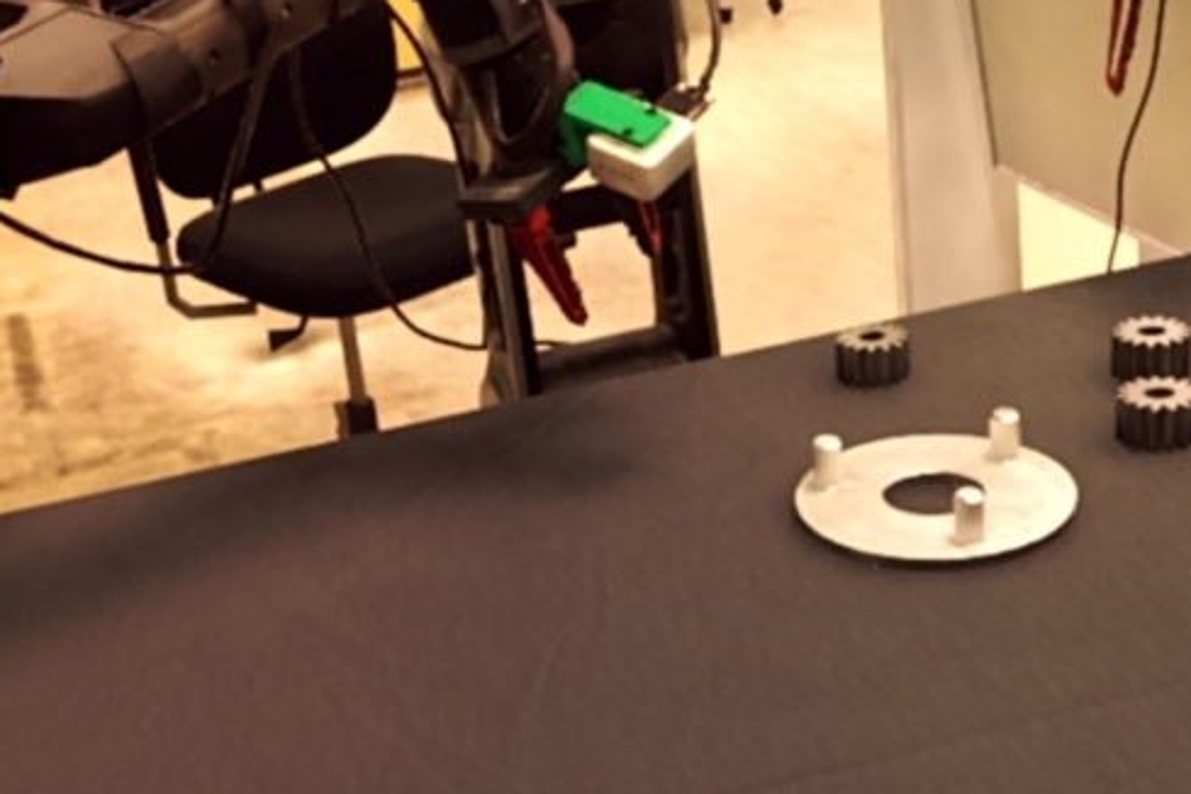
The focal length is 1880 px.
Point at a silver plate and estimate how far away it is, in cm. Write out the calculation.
Pixel: (1009, 502)
Opposite edges: (796, 518), (1068, 476)
Apparent size = √((1068 − 796)² + (518 − 476)²) = 275 px
True size ≈ 13.9 cm
Depth = focal length × true size ÷ apparent size = 1880 × 13.9 ÷ 275 = 95.0 cm
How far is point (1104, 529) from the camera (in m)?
0.913
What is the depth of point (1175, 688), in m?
0.788
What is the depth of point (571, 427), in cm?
110.6
